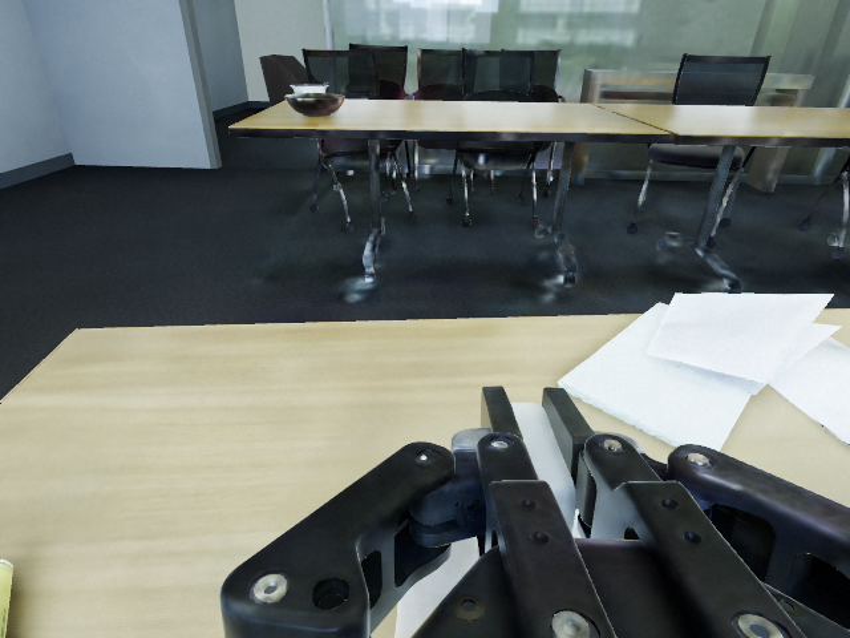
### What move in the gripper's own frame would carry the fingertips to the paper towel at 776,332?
right 0.249 m, then down 0.037 m, then forward 0.226 m

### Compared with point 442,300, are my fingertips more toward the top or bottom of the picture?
bottom

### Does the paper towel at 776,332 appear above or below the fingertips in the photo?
above

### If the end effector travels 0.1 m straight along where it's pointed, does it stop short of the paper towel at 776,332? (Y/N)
Y

